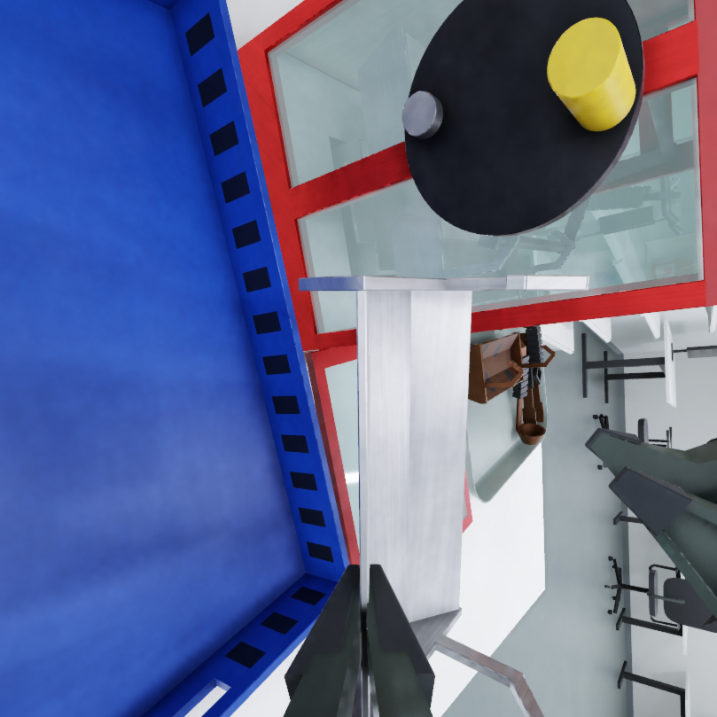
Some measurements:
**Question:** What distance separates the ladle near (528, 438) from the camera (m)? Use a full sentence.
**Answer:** The ladle near (528, 438) appears at a camera distance of 0.501m.

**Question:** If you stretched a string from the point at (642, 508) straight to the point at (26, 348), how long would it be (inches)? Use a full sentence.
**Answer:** Taking depth into account, the point at (642, 508) and the point at (26, 348) are 9.7in apart.

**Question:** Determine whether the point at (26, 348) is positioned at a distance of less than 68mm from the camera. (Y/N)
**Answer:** N

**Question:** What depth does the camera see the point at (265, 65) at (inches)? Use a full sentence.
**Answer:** The distance from the camera to the point at (265, 65) is 8.7in.

